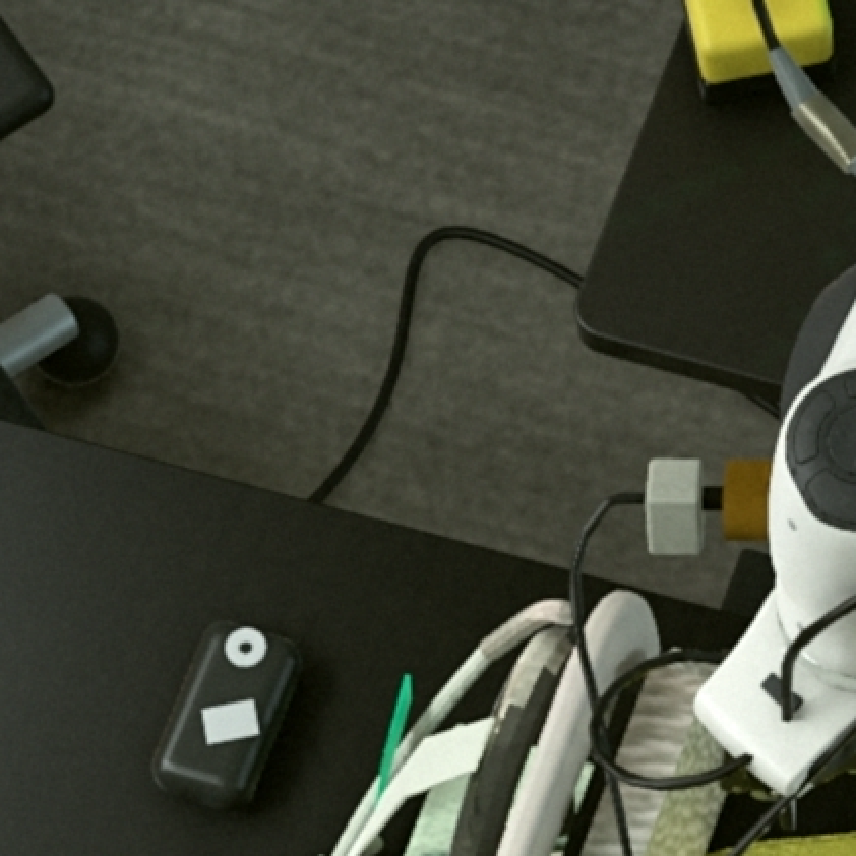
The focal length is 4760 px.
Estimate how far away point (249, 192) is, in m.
3.56
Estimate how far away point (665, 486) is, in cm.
218.7
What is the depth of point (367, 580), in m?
2.64
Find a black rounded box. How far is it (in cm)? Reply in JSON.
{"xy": [214, 702], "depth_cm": 258.6}
